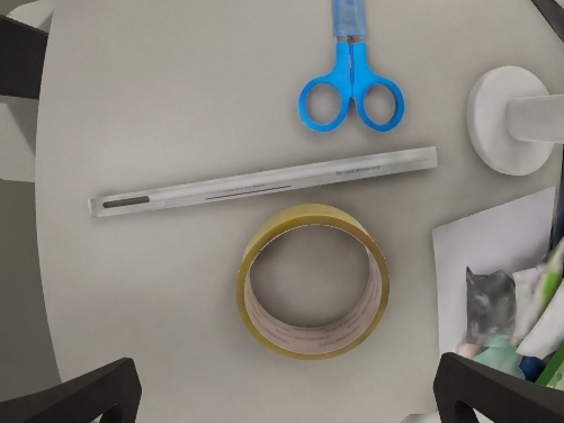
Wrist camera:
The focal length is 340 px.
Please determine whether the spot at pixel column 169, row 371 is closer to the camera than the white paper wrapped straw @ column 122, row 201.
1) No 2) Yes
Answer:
1)
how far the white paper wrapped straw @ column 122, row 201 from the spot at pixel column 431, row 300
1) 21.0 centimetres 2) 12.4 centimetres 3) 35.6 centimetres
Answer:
1)
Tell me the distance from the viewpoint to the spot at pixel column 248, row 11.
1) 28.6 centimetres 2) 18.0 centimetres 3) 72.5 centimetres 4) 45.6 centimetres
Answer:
2)
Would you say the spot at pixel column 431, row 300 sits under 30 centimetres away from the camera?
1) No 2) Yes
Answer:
2)
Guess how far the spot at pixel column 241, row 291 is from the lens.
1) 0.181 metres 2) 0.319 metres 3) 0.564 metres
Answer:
1)
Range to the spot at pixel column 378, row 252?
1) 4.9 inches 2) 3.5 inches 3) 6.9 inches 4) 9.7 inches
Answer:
3)
